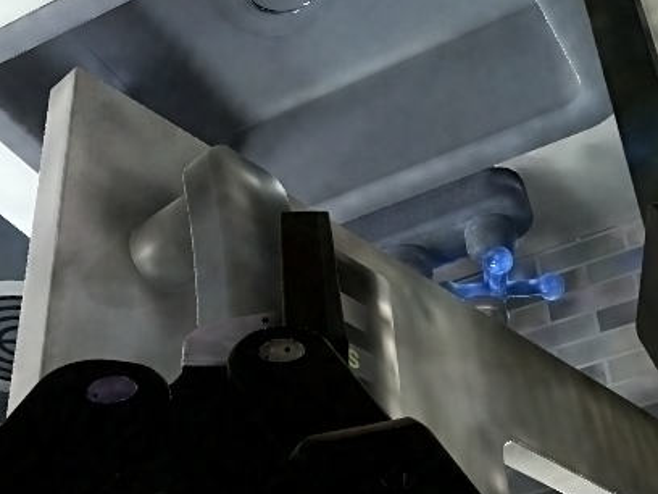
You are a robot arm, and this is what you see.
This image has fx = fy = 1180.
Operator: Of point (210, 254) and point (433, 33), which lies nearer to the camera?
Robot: Point (210, 254), it seems.
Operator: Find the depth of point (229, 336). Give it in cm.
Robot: Estimated at 13.7 cm.
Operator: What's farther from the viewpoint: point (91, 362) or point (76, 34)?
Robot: Point (76, 34) is the farther one.
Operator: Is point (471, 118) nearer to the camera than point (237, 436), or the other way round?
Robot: Point (237, 436).
